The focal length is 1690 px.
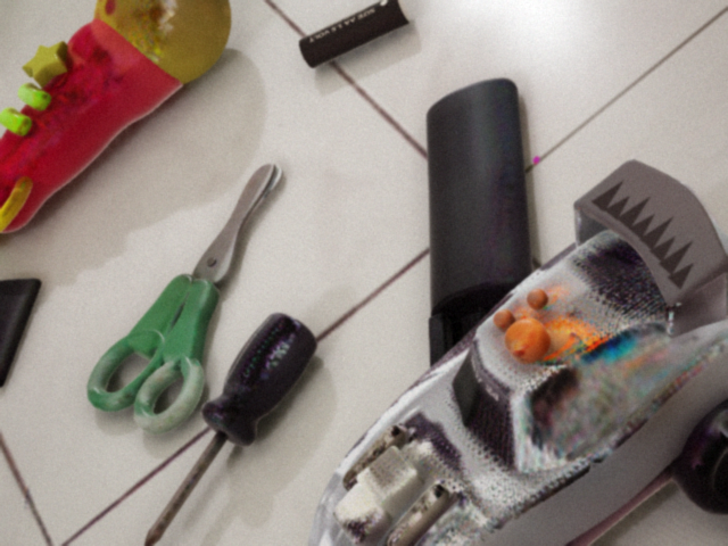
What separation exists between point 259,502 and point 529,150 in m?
0.17

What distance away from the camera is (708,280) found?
45.7cm

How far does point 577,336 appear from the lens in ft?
1.54

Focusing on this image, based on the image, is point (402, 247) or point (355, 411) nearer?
point (355, 411)

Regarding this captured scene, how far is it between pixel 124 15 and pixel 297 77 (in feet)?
0.26

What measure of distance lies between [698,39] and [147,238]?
24.6cm

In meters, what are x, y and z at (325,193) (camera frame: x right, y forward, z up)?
(-0.015, 0.682, 0.032)

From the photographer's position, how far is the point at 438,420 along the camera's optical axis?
1.637 feet

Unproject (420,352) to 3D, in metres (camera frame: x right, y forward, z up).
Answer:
(0.020, 0.602, -0.028)

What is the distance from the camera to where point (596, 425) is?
0.47 metres

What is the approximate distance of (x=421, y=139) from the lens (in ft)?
2.21

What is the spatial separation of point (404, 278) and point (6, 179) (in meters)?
0.21

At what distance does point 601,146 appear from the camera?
623 mm

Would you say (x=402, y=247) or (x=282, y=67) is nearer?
(x=402, y=247)

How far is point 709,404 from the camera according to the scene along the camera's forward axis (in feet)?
1.54

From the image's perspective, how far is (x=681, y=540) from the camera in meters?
0.50

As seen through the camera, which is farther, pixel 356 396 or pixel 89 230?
pixel 89 230
